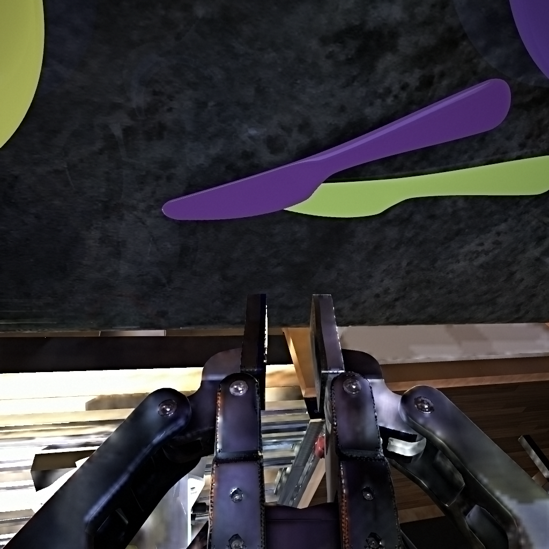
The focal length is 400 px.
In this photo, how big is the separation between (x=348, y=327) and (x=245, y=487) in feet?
1.395

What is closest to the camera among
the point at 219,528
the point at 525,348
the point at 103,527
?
the point at 219,528

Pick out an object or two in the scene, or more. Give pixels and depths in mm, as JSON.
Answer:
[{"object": "green utensil", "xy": [512, 176], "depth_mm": 217}, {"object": "purple plastic knife", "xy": [463, 120], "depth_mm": 188}]

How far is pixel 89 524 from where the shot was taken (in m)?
0.087

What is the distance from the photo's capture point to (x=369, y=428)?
0.102 m

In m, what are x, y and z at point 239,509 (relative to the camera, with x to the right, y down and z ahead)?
(-0.007, 0.050, 0.084)

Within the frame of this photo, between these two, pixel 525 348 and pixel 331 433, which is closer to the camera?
pixel 331 433

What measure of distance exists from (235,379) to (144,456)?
3.0cm

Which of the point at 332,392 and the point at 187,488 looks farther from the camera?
the point at 187,488

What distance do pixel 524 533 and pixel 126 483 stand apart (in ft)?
0.292

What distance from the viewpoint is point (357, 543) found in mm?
79

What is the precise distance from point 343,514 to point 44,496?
45.2cm

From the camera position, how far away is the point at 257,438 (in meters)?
0.100

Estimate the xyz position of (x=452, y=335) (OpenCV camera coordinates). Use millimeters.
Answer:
(234, 81, 522)

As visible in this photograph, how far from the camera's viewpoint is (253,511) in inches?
3.29

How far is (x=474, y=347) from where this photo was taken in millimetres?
511

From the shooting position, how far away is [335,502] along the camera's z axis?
0.097 m

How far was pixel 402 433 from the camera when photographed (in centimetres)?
10.8
